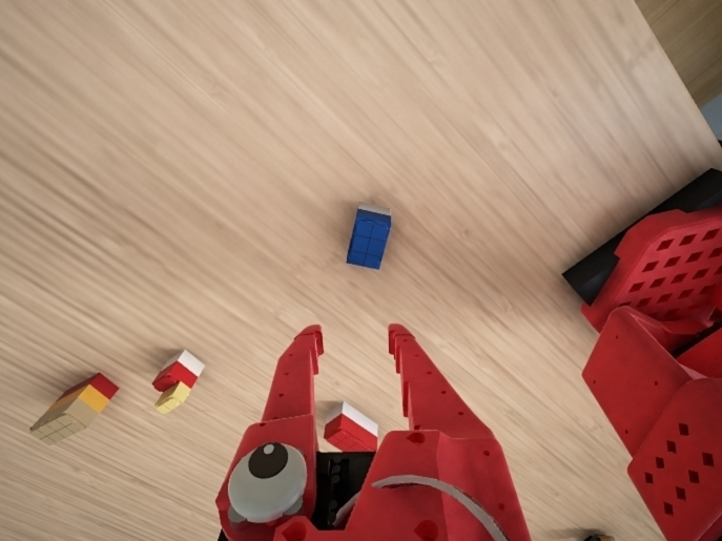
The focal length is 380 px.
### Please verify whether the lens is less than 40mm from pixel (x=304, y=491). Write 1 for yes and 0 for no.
0

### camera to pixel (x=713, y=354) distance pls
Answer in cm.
Looks like 14.7cm.

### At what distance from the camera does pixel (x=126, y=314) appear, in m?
Close to 0.222m.

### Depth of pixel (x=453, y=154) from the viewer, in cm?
About 16.8cm.

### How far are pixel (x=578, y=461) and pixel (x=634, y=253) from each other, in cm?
Looks like 18.0cm.

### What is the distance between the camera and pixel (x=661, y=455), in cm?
Pixel (x=661, y=455) sits about 12.3cm away.

